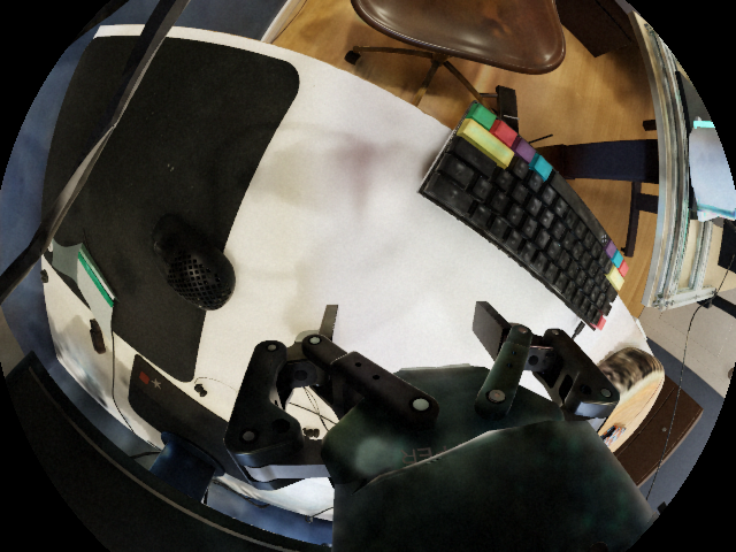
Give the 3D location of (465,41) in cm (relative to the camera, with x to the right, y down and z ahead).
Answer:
(20.6, -49.5, 36.5)

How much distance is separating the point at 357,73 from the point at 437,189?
91.3 centimetres

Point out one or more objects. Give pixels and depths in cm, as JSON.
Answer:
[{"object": "black computer mouse", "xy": [191, 276], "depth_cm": 19.4}, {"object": "black keyboard", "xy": [505, 189], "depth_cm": 18.4}]

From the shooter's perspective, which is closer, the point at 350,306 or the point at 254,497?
the point at 350,306

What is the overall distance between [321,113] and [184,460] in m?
0.542

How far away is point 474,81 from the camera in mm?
769

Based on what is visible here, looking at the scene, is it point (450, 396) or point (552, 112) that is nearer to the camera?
point (450, 396)

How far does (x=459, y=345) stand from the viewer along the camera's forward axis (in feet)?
0.867

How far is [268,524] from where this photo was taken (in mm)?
365

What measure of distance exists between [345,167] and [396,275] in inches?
4.19

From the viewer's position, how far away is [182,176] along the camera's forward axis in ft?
0.649

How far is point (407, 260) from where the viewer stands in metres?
0.233

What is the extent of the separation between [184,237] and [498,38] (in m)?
0.686

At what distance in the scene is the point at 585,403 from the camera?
0.062 m

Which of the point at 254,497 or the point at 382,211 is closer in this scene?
the point at 382,211

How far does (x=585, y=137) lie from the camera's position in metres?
0.817

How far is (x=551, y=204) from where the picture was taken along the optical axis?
19.3 cm

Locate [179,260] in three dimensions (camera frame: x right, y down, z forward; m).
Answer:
(-0.167, -0.014, 0.189)
